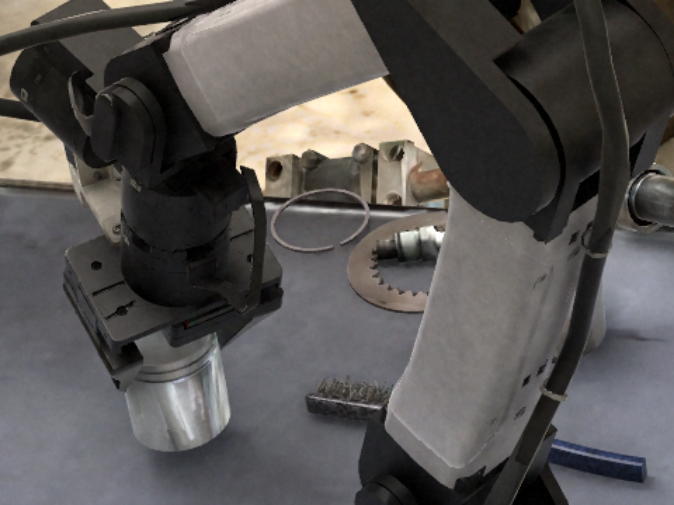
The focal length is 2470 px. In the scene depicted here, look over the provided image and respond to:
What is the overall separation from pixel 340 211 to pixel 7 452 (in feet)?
0.909

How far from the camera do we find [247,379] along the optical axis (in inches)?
57.58

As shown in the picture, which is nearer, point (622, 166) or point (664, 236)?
point (622, 166)

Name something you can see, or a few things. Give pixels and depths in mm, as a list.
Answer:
- spark plug (416, 243): 1518 mm
- blue handled wire brush (358, 410): 1409 mm

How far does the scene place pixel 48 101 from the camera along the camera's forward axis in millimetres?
1246

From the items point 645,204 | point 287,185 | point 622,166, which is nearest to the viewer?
point 622,166

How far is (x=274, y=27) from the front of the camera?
107.1cm

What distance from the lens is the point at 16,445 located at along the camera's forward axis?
144.7cm

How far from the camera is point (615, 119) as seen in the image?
3.023 feet

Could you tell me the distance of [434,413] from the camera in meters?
1.125

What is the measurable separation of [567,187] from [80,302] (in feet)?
1.363

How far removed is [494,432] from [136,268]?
0.245m

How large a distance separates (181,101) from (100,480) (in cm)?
34.4

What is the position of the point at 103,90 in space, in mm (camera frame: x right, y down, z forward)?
(-109, -76, 1158)

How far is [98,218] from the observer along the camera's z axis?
1319 millimetres

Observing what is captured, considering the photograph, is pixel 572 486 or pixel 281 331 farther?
pixel 281 331

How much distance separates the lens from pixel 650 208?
1480mm

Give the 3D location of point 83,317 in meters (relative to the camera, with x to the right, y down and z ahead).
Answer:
(-0.135, 0.035, 1.319)
